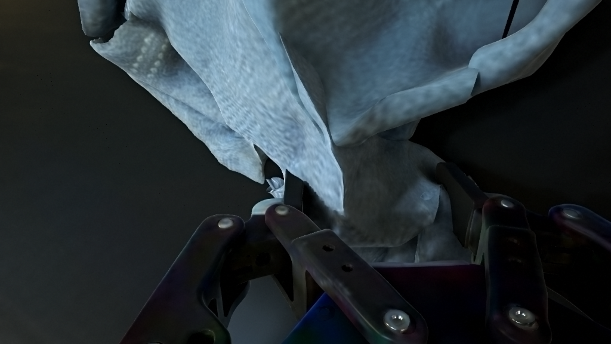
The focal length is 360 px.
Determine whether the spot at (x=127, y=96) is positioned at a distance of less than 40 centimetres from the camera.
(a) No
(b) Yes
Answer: (b)
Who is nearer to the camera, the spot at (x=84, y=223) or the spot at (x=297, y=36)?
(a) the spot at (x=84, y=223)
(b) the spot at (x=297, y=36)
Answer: (b)
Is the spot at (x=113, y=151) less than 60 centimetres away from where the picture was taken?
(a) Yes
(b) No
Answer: (a)
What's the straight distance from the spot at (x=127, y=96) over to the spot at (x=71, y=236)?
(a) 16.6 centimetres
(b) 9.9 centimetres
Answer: (a)
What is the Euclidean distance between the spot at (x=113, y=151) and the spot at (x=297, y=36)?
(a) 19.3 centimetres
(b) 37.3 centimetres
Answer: (a)
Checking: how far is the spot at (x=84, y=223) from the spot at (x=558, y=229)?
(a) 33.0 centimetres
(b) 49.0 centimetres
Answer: (a)
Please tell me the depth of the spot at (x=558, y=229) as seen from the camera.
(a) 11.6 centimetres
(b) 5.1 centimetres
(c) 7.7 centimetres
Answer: (a)
